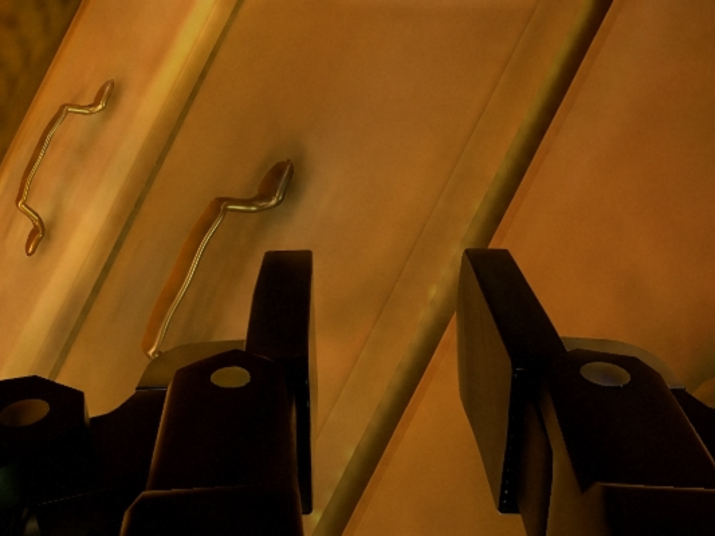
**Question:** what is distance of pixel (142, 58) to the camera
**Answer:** Estimated at 47.7 centimetres.

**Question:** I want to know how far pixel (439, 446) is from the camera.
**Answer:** It's roughly 19.6 centimetres from the lens.

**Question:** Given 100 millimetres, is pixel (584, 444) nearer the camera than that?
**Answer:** Yes

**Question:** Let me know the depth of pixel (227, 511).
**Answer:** Its depth is about 4.8 centimetres.

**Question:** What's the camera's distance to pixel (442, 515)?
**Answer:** It's roughly 18.8 centimetres from the lens.

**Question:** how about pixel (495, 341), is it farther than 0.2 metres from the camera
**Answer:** No

